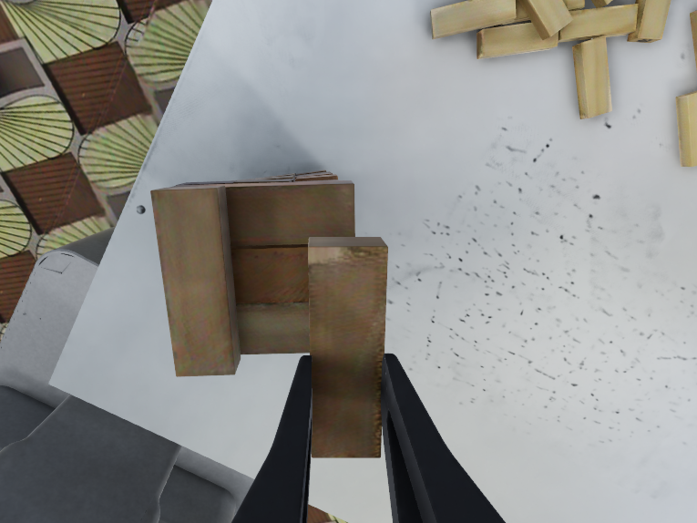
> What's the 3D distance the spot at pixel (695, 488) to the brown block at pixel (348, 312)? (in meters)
0.47
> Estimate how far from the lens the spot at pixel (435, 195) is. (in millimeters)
302
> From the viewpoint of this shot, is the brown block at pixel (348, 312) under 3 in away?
Nope
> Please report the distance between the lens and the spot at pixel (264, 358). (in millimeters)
328
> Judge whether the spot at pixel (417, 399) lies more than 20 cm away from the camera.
Nope
